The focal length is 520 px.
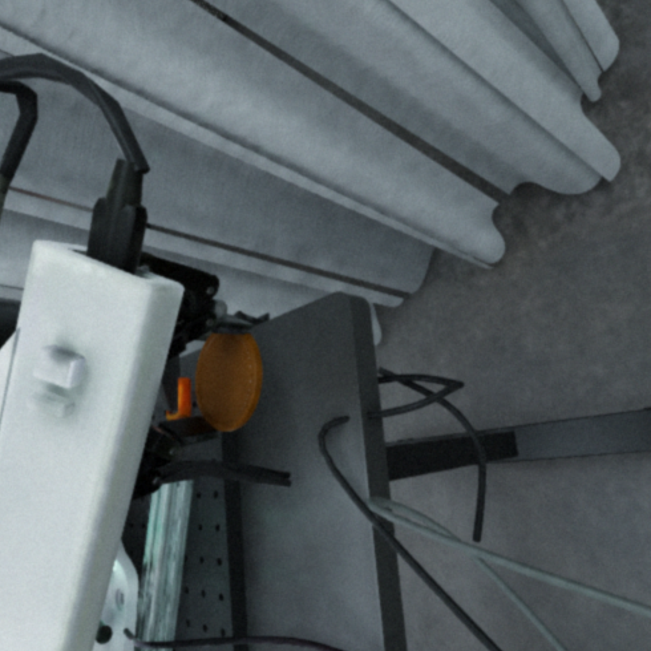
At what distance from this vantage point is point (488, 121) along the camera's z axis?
2.691 ft

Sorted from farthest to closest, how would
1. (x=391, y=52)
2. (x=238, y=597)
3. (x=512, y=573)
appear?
(x=512, y=573) > (x=391, y=52) > (x=238, y=597)

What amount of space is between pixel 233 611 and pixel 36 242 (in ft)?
1.110

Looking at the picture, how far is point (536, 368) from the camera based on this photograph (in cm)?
111.1

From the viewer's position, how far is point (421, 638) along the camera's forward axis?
121.6 centimetres

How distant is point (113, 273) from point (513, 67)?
775mm

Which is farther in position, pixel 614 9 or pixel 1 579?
pixel 614 9

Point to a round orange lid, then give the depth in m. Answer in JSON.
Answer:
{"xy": [227, 397], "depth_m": 0.327}

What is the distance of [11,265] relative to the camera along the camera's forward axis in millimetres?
787

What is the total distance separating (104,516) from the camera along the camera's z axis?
146 millimetres

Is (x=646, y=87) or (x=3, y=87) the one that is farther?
(x=646, y=87)

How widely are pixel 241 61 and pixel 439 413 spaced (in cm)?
87.2

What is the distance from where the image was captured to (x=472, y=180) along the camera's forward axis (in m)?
1.275

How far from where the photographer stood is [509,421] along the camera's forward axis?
113.6 centimetres

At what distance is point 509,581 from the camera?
3.580 feet

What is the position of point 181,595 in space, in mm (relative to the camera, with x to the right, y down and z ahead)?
(-122, 229, 426)

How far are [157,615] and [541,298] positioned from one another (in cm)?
97.2

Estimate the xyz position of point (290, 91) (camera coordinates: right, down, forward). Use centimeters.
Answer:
(-5.4, -35.2, 80.0)
